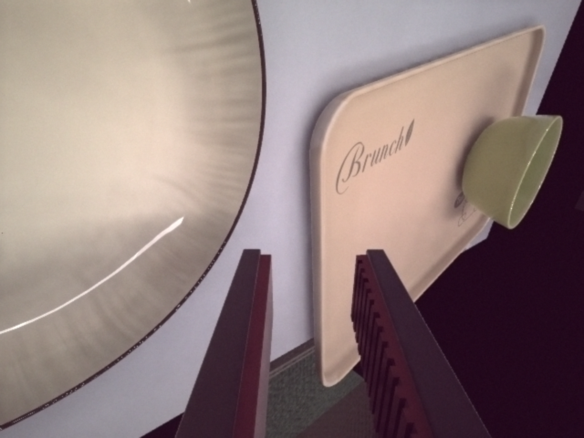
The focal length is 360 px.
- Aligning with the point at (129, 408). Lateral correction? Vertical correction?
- You point straight at the point at (129, 408) after moving 89 mm left and 107 mm down.
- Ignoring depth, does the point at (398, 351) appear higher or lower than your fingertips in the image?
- The point at (398, 351) is lower in the image.
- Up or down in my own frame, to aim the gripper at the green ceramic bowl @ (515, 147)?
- For pointing at the green ceramic bowl @ (515, 147), the required vertical shift in the end effector's frame is down.
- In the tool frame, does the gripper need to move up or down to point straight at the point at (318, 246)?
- For pointing at the point at (318, 246), the required vertical shift in the end effector's frame is down.
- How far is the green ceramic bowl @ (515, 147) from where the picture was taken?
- The green ceramic bowl @ (515, 147) has a depth from the camera of 344 mm.
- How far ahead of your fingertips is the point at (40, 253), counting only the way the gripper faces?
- Counting only the direction the gripper points, the point at (40, 253) is ahead of the jaw tips by 21 mm.
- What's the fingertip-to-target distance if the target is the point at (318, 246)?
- The distance separating the point at (318, 246) from the fingertips is 134 mm.
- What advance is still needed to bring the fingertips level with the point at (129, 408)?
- Counting only the direction the gripper points, the point at (129, 408) is ahead of the jaw tips by 43 mm.
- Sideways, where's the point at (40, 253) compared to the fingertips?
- Relative to the jaws, the side-to-side position of the point at (40, 253) is 89 mm left.
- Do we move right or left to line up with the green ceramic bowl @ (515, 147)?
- Aligning the TCP with the green ceramic bowl @ (515, 147) requires a shift to the right.
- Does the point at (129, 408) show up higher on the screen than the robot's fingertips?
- No.
